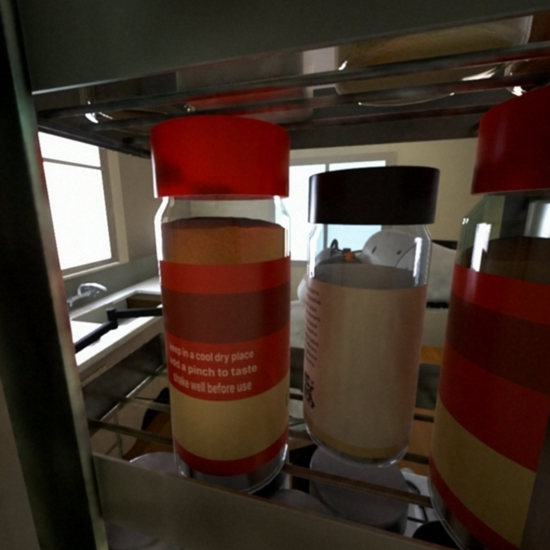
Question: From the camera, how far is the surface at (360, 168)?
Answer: 0.079 m

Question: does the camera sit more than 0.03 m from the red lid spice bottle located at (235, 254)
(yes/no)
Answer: yes

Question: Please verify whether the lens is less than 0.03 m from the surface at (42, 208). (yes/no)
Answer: no

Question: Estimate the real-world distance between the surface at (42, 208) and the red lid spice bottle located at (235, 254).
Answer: 0.048 m

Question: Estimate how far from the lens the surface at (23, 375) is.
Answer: 0.076 m

